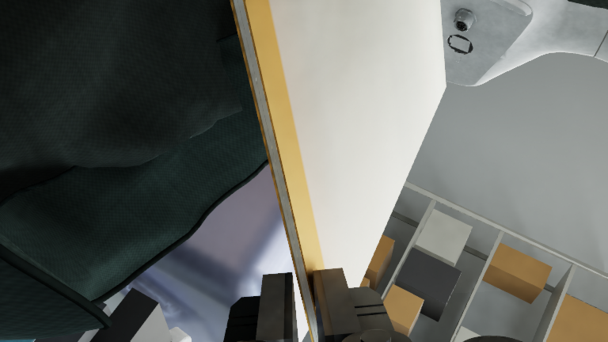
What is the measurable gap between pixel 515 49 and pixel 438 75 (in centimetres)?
32.5

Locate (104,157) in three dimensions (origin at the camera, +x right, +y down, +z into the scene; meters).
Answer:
(-0.057, -0.004, 0.194)

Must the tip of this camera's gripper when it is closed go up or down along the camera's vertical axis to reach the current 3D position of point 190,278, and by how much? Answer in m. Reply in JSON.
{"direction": "down", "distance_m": 0.039}

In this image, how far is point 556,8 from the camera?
1.689ft

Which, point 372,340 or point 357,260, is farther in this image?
point 357,260

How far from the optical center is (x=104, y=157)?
19.4cm

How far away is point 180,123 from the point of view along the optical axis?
0.210m

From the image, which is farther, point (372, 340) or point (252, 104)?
point (252, 104)

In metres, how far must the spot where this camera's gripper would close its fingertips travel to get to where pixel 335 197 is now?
0.033

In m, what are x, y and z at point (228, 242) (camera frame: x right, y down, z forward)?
(-0.050, 0.048, 0.454)

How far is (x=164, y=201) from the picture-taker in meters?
0.216

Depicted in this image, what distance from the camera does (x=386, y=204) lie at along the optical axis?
21.0 centimetres

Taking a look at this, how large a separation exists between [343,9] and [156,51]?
0.218ft

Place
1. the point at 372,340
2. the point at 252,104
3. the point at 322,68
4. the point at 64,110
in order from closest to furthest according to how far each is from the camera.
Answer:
1. the point at 372,340
2. the point at 322,68
3. the point at 64,110
4. the point at 252,104

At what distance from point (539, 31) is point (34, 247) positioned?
0.465 m

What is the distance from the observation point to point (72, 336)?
0.296 m

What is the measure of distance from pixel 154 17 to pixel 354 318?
4.76 inches

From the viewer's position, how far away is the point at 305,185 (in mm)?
150

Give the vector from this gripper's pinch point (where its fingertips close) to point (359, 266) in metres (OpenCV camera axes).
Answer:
(0.014, -0.008, 0.036)

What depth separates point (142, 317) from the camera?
0.312 meters

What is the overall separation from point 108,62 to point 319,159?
0.074 meters

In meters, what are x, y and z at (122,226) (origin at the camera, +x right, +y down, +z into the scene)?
(-0.053, 0.016, 0.199)

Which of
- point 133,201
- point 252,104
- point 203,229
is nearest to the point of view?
point 133,201

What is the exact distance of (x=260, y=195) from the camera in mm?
470

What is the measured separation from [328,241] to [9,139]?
0.268 feet

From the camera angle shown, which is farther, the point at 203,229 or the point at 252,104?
the point at 203,229

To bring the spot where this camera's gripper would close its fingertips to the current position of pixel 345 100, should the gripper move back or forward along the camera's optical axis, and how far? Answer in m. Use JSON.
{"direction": "forward", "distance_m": 0.019}
